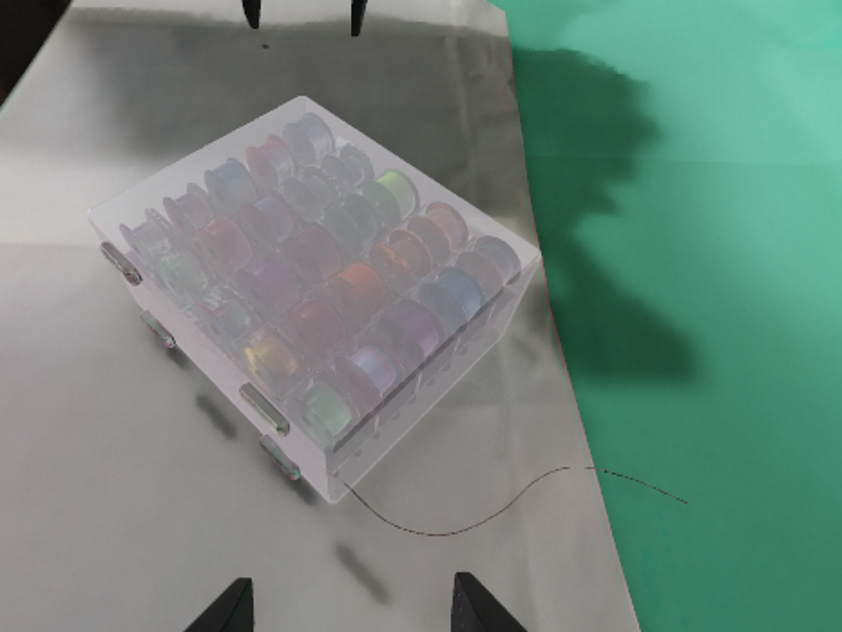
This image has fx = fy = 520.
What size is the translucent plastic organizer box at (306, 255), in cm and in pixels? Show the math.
Actual size ≈ 12.5 cm
Endpoints: (199, 148), (445, 394)
Size in the image = √((445 - 199)² + (394 - 148)²) = 348 px
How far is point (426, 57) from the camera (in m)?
0.320
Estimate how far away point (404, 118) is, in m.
0.287
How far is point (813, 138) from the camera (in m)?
0.293
